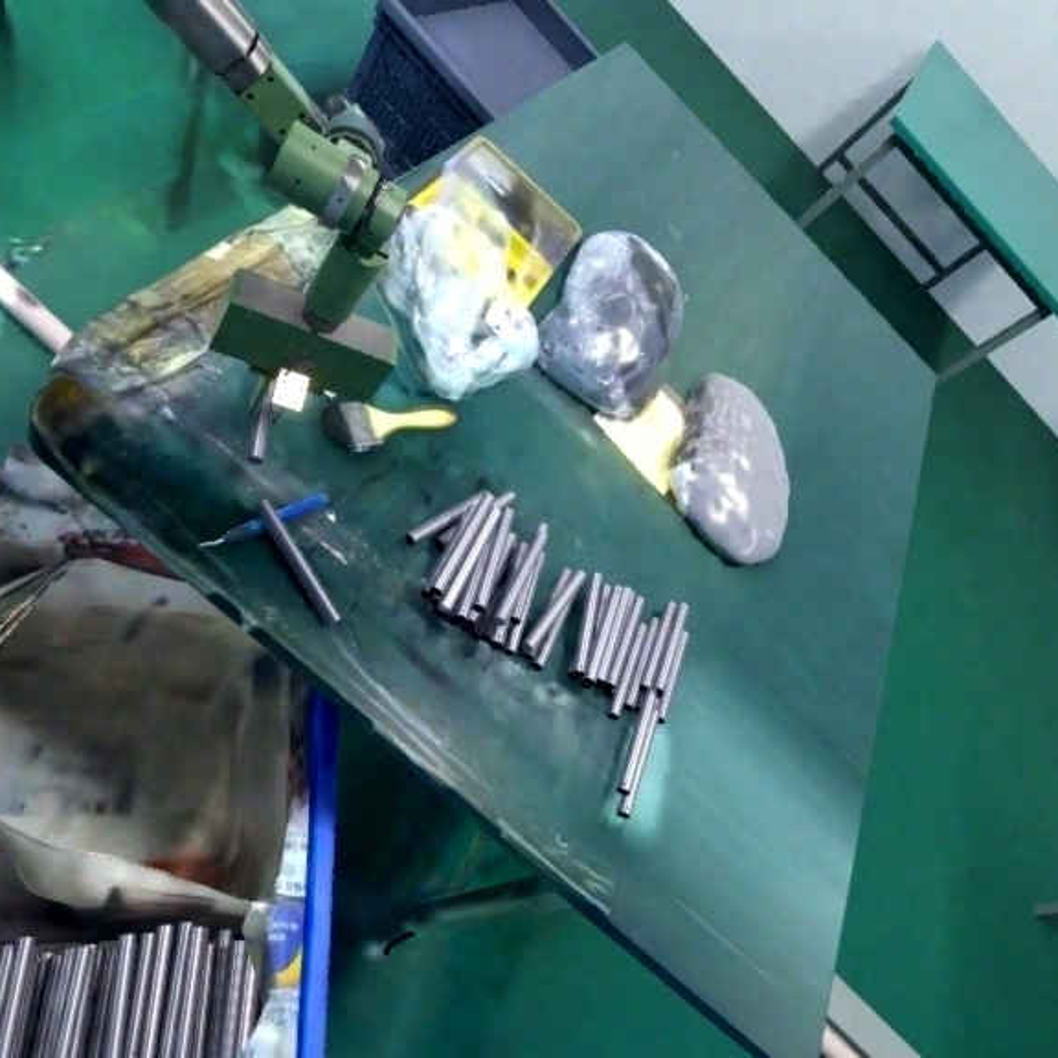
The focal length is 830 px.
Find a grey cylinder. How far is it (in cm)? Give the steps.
Pixel: (278, 524)
Endpoints: (260, 501), (336, 622)
Apparent span = √((336 - 260)² + (622 - 501)²) = 143 px
True span ≈ 14.1 cm
Distance = focal length · true span / apparent span = 830 · 14.1 / 143 = 81.8 cm
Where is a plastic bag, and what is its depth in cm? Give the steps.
Pixel: (443, 307)
Endpoints: (428, 204), (477, 390)
Apparent span = √((477 - 428)² + (390 - 204)²) = 192 px
True span ≈ 25.8 cm
Distance = focal length · true span / apparent span = 830 · 25.8 / 192 = 111.5 cm
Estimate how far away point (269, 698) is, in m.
1.14
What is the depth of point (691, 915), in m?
0.93
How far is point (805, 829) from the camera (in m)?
1.09
